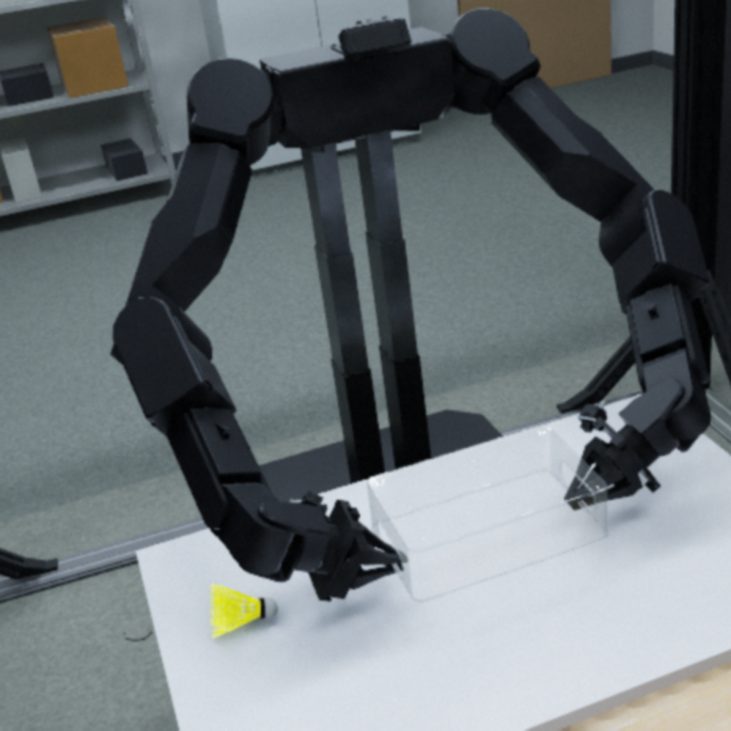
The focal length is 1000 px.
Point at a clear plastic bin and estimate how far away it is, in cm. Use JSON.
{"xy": [453, 508], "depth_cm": 114.8}
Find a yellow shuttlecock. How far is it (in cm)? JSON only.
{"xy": [266, 610], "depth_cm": 118.9}
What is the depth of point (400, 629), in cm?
116.1
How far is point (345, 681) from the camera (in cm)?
110.1
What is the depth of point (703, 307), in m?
2.46
